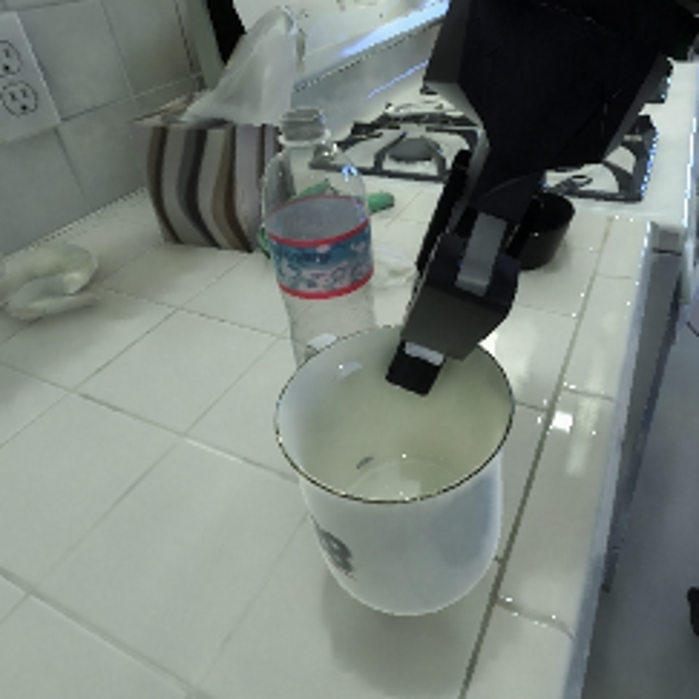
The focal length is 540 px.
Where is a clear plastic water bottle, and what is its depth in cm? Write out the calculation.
Location: (306, 214)
Opposite edges: (267, 242), (370, 227)
Size in the image = √((370 - 267)² + (242 - 227)²) = 104 px
Actual size ≈ 6.0 cm
Distance from the camera = focal length × actual size / size in the image = 540 × 6.0 / 104 = 31.2 cm
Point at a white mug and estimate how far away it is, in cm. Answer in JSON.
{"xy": [392, 473], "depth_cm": 27.1}
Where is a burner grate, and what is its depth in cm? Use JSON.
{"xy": [637, 185], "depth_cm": 63.6}
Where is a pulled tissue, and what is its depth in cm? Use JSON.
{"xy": [266, 44], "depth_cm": 48.5}
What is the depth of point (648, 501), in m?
1.30
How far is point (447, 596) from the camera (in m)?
0.21
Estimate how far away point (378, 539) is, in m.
0.19
